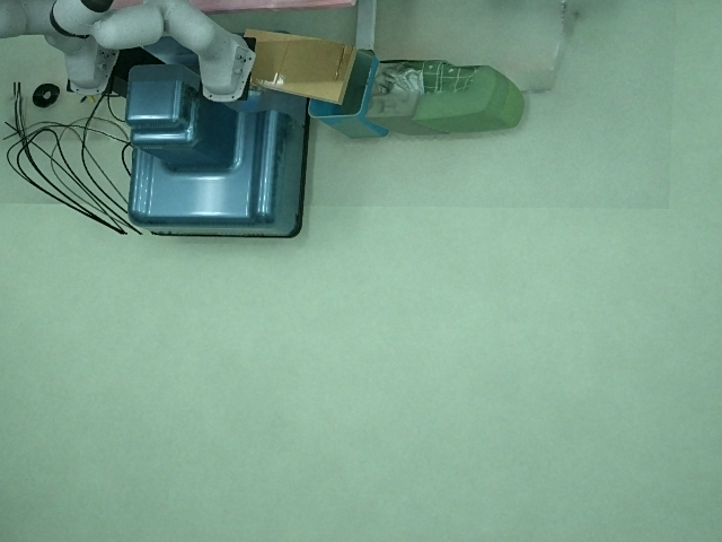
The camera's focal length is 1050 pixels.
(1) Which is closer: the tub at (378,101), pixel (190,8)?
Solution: pixel (190,8)
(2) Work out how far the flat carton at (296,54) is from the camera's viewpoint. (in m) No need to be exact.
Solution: 3.6
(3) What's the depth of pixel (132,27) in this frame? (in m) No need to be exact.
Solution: 2.9
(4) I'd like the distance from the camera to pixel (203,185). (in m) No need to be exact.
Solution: 3.7
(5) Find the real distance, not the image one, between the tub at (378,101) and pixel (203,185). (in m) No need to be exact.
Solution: 0.7
